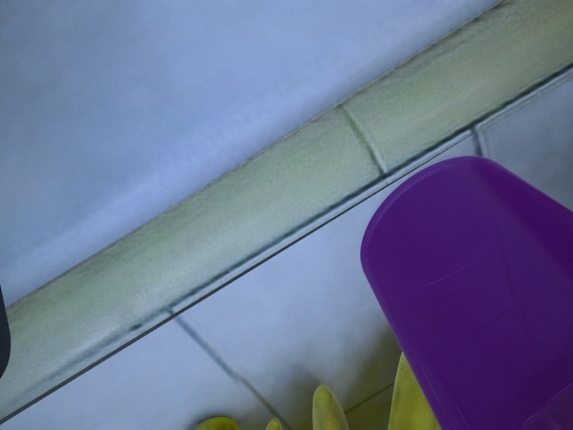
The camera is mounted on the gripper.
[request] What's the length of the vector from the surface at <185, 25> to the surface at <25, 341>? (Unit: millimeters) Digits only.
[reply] 121
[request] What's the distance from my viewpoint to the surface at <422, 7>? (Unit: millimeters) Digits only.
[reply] 200
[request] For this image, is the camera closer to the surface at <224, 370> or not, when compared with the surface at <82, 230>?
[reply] nope
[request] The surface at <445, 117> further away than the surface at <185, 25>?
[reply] nope
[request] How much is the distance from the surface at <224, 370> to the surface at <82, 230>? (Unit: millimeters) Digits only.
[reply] 71
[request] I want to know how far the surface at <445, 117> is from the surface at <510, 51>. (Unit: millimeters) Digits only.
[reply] 27
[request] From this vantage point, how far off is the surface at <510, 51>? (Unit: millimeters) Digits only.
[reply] 196
